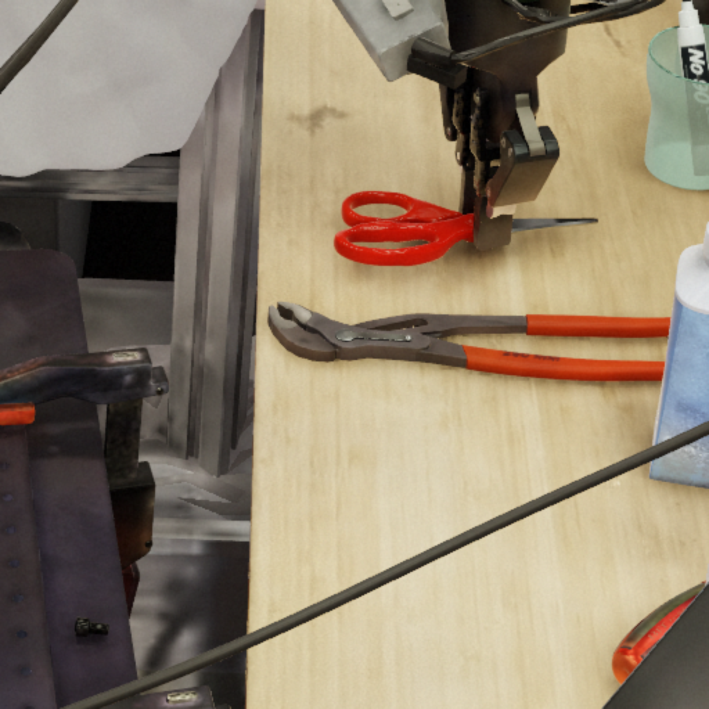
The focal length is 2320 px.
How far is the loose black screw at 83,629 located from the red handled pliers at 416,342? About 0.27 meters apart.
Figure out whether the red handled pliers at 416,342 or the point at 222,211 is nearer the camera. The red handled pliers at 416,342, by the look of it.
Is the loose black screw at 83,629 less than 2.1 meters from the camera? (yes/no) yes
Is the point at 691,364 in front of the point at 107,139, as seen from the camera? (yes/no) yes
